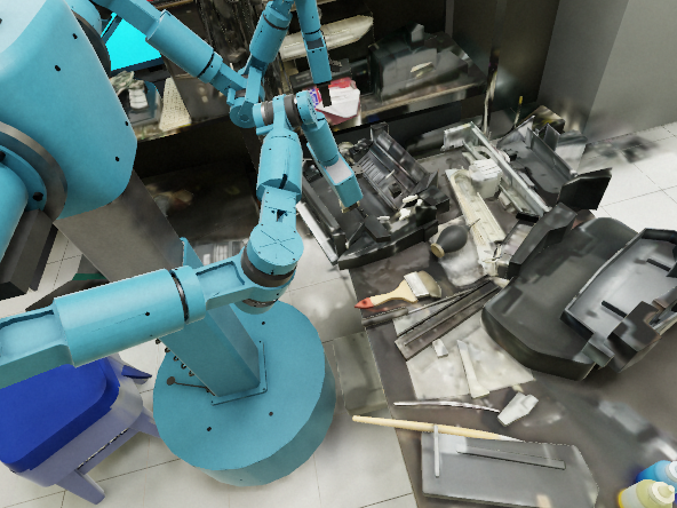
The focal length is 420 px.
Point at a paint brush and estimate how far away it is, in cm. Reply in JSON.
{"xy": [408, 286], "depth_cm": 90.8}
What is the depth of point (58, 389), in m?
1.230
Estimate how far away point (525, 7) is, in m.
2.050
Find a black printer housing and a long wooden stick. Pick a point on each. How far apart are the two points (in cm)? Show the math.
Black printer housing: at (530, 335), depth ~ 73.7 cm
Long wooden stick: at (474, 434), depth ~ 70.0 cm
Gap in the image plane ~ 19.1 cm
Depth gap = 73.7 - 70.0 = 3.7 cm
Straight-line distance = sqrt(gap in the image plane**2 + depth gap**2) = sqrt(19.1**2 + 3.7**2) = 19.5 cm
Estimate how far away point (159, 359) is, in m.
1.740
